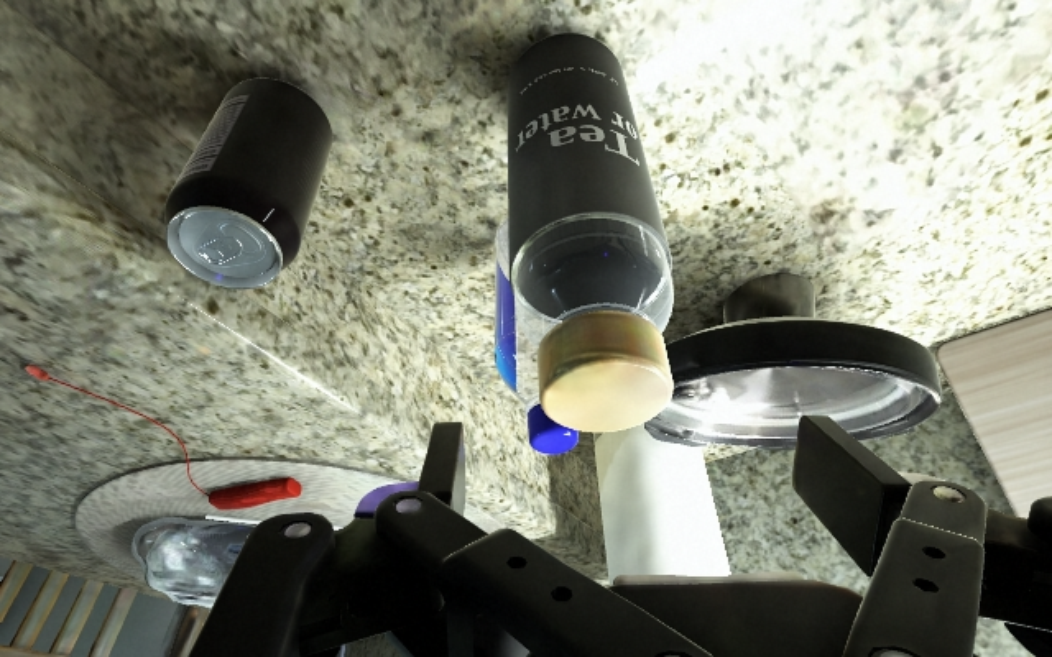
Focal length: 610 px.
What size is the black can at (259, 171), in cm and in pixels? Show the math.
Actual span ≈ 12.5 cm
Endpoints: (205, 280), (300, 89)
Span in the image = sqrt((300 - 205)^2 + (280 - 89)^2) = 213 px
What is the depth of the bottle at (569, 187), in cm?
28.2
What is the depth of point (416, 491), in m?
0.11
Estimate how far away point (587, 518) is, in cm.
69.6
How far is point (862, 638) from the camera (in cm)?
7.3
